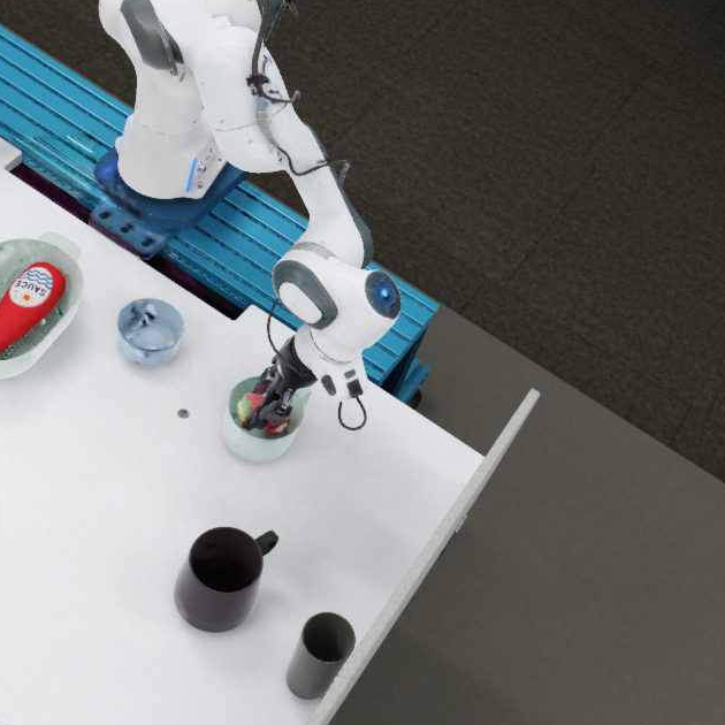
Input: Could you tell me how far apart the spot at pixel column 663, row 254 and the spot at pixel column 304, row 497 really are? Round it.
Output: 6 feet
Input: From this vantage point, how far off is the red sauce bottle @ column 17, row 317? Round it.
Output: 7 feet
Input: The round blue container @ column 145, row 344 is how far from the camera? Round it.
Output: 7 feet
Input: Camera-to-spot at pixel column 304, row 497 range? Round it.
Output: 7 feet
